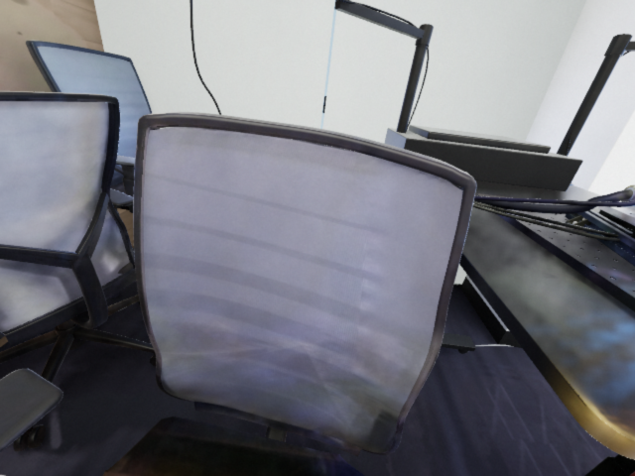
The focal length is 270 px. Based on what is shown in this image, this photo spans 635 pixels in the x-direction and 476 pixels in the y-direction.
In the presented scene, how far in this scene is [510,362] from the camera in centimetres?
135.1

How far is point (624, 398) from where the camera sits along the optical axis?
0.185 meters

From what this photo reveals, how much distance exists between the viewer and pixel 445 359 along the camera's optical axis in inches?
51.98

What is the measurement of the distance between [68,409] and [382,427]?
1.124m

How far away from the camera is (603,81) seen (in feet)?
2.527

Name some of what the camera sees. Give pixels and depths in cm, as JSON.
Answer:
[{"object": "dark grey panel", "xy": [448, 135], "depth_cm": 76.4}, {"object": "chair", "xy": [266, 226], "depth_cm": 39.6}]

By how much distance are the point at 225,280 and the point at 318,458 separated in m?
0.382

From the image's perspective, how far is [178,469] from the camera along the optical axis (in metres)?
0.448

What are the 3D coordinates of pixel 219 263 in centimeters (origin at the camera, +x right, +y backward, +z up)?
(-14.5, -40.1, -3.8)

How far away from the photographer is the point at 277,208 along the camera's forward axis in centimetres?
39.1

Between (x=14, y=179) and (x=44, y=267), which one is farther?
(x=44, y=267)

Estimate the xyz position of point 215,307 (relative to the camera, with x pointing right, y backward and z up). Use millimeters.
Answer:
(-154, -409, -106)

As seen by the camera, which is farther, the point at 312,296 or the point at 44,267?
the point at 44,267

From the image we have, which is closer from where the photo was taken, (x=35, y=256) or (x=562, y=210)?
(x=562, y=210)

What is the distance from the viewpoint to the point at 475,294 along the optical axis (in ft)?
5.587

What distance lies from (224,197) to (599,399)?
0.418m

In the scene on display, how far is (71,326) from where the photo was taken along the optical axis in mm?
1032

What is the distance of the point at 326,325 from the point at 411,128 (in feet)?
2.657
